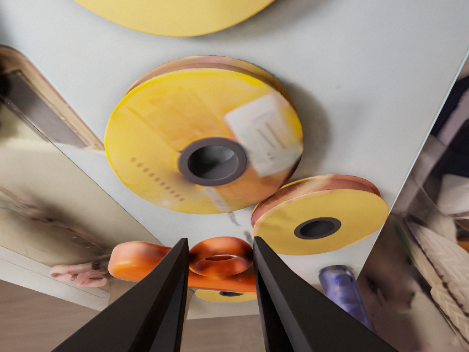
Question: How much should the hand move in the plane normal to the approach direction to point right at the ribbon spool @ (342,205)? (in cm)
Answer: right: 10.0 centimetres; down: 2.5 centimetres

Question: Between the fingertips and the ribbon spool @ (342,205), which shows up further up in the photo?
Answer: the ribbon spool @ (342,205)

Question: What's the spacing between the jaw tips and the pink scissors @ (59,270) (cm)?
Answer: roughly 30.5 centimetres

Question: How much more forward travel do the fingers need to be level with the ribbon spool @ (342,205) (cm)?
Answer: roughly 7.3 centimetres

